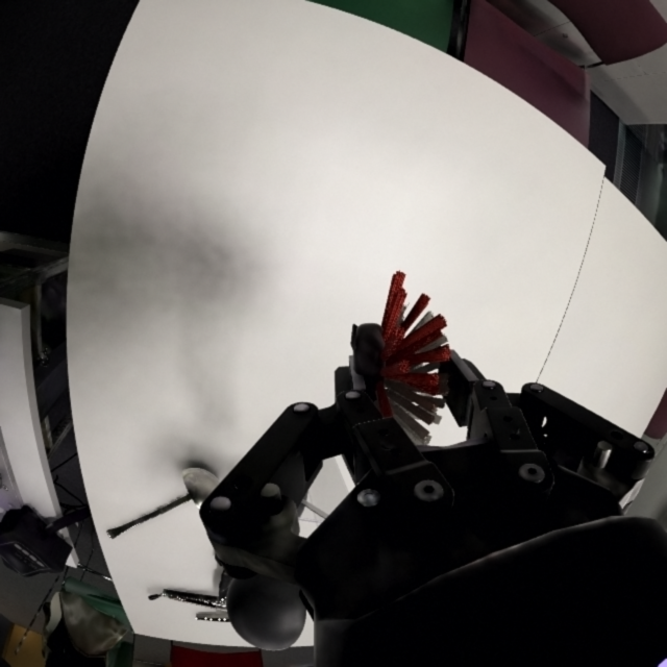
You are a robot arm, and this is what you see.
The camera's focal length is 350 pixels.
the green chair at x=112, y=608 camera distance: 96.8 cm
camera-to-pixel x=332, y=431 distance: 11.6 cm
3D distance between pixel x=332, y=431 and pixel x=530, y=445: 6.5 cm
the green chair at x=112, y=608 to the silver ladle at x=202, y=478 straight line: 141.8 cm
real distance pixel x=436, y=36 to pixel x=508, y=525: 85.6 cm
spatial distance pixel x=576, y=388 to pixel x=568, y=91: 79.9 cm
